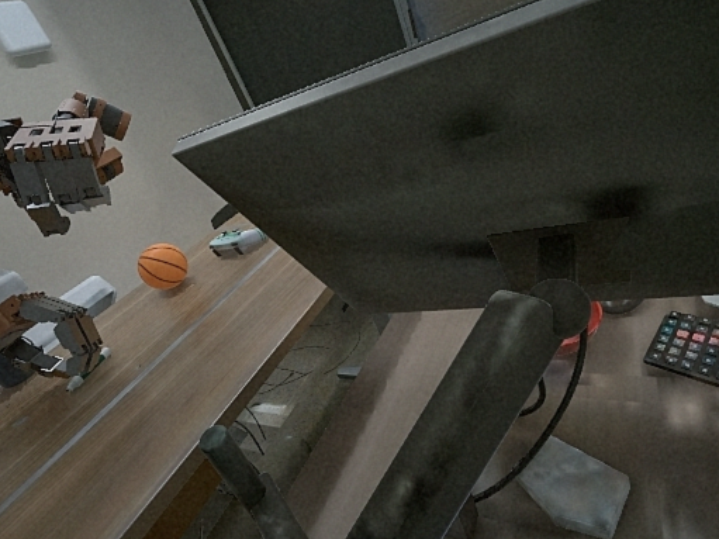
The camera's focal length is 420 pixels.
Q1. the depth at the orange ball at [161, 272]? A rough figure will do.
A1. It's roughly 103 centimetres from the lens.

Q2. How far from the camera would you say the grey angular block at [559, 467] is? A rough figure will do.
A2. Approximately 49 centimetres.

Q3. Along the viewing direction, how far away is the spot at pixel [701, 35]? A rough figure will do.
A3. I'd estimate 22 centimetres.

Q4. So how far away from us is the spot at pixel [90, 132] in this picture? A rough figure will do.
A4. Roughly 71 centimetres.

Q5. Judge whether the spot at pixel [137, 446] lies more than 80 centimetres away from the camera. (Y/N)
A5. N

